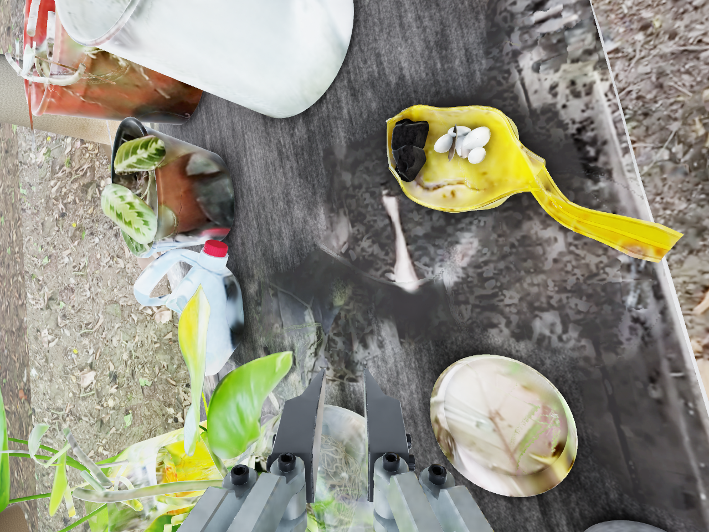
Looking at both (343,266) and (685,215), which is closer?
(343,266)

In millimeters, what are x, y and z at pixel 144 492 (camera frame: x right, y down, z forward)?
(-131, 142, 256)

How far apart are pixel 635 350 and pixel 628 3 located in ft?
2.957

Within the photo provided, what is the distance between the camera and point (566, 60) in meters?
0.311

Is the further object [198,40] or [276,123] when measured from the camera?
[276,123]

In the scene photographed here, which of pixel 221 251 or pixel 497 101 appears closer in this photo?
pixel 497 101

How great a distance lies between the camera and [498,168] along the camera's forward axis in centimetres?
33.6

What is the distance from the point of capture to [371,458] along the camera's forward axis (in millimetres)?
127

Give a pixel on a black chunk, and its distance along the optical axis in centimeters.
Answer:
(406, 127), 36.6 centimeters

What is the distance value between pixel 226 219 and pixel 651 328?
0.468 m

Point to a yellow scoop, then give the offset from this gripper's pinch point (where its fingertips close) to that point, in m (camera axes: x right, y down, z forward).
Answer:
[503,159], offset (0.126, -0.135, 0.146)

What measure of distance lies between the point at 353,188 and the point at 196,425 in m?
0.263

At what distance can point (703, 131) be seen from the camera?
77.9 cm

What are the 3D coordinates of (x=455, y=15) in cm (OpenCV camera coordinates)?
(8.9, -22.0, 36.0)

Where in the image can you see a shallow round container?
(517, 431)

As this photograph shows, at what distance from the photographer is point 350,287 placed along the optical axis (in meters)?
0.432

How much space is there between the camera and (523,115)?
12.97 inches

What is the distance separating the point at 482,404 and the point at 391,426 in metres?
0.243

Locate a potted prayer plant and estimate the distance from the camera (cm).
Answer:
[171, 188], 47.5 cm

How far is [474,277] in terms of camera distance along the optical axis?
355mm

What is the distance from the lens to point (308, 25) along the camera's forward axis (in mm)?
376
